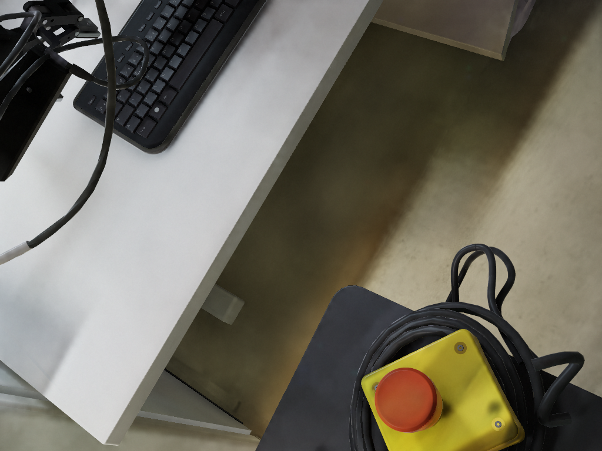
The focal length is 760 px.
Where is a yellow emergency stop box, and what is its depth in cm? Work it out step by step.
Location: (422, 393)
Opposite edges: (383, 437), (498, 381)
Apparent span = √((498 - 383)² + (437 - 381)²) = 128 px
Physical span ≈ 8.5 cm
Depth = focal length · physical span / apparent span = 760 · 8.5 / 128 = 50.5 cm
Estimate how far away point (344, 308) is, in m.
0.62
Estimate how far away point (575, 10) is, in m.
1.57
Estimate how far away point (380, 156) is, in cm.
163.7
